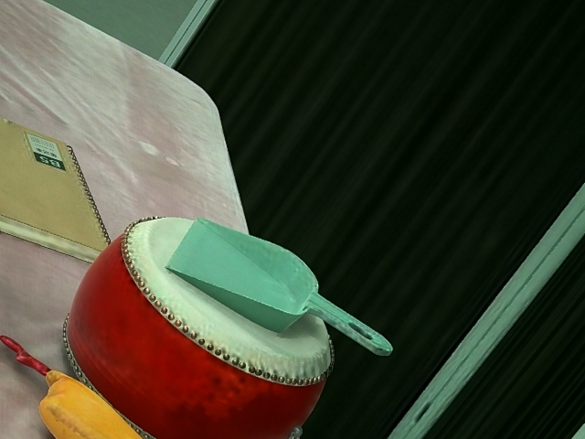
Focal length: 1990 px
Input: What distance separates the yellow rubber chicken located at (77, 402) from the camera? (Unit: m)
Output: roughly 1.59 meters
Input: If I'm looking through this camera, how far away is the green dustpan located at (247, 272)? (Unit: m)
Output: roughly 1.75 meters
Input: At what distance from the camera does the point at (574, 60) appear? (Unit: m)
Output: roughly 2.65 meters
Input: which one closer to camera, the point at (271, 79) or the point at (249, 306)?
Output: the point at (249, 306)
